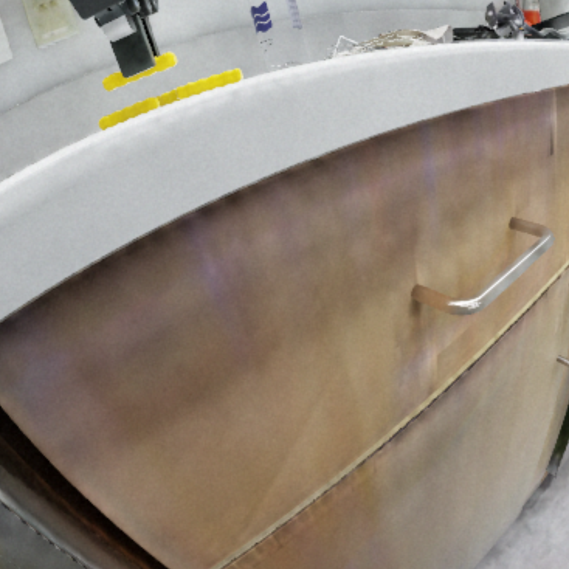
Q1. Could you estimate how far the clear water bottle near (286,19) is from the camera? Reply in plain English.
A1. The clear water bottle near (286,19) sits about 54.3 cm away.

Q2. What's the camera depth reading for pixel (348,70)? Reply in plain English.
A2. 12.1 cm from the camera.

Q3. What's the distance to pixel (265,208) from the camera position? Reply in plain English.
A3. It's about 14.0 cm away.

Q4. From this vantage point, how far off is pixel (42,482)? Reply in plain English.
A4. 12.4 cm.

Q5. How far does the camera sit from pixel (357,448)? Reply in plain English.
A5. It's about 21.6 cm away.

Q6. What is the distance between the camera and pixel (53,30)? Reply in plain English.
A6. Approximately 52.0 cm.

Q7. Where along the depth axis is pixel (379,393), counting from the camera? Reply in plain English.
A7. 21.1 cm from the camera.

